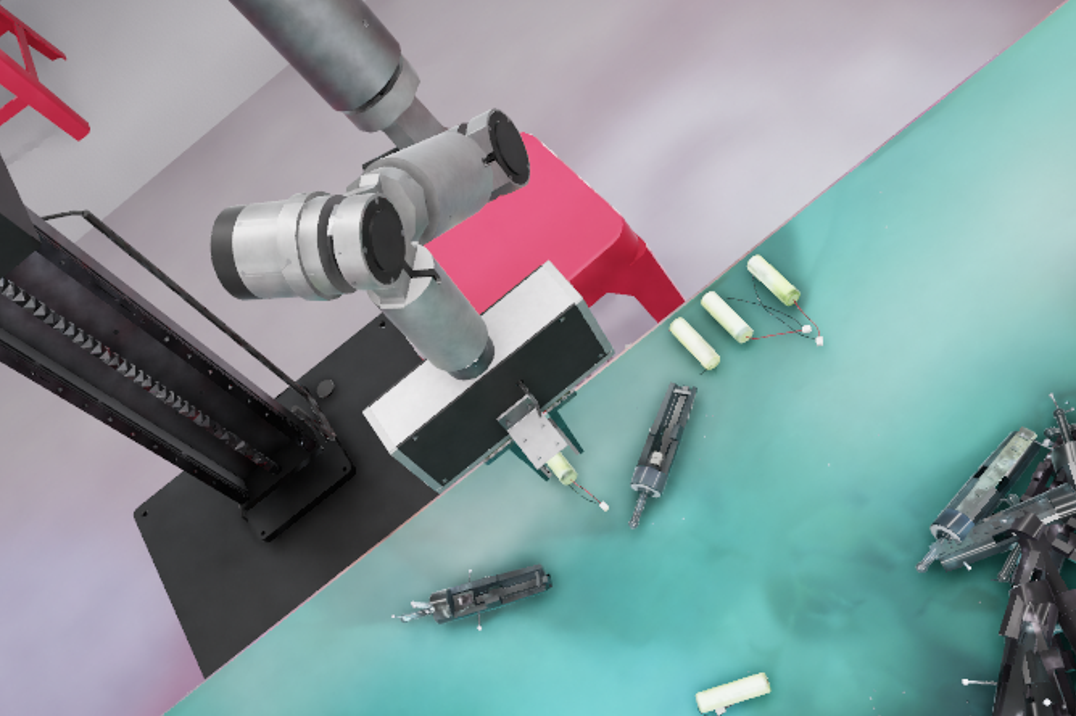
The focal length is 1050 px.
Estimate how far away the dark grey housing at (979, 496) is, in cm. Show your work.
True span ≈ 10.3 cm
Edge pixels: (940, 543), (1034, 432)
Span in pixels = √((1034 − 940)² + (543 − 432)²) = 145 px
Depth = focal length × true span / span in pixels = 1050 × 10.3 / 145 = 74.6 cm
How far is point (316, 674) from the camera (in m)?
0.885
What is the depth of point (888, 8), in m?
1.826
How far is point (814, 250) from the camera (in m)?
0.860
